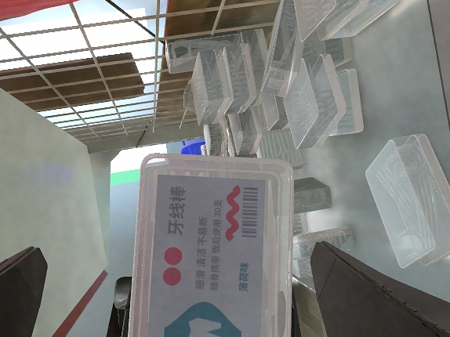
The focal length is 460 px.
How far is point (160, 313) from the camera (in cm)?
16.0
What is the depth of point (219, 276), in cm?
16.2
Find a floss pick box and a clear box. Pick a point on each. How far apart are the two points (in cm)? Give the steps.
Floss pick box: pixel (243, 124), depth: about 54.7 cm
Clear box: pixel (417, 210), depth: about 29.7 cm
Difference across the image: about 12.2 cm
Depth difference = 54.7 - 29.7 = 25.0 cm
Total distance = sqrt(difference across the image^2 + depth difference^2) = sqrt(12.2^2 + 25.0^2) = 27.8 cm
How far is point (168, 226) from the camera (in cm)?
16.5
